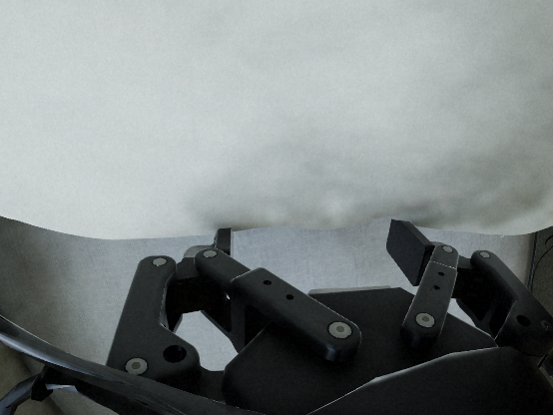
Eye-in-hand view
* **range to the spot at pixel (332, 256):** 236 millimeters
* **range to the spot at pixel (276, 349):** 75 millimeters
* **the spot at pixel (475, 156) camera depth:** 108 millimeters
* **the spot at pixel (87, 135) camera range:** 92 millimeters
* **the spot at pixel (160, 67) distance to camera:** 82 millimeters
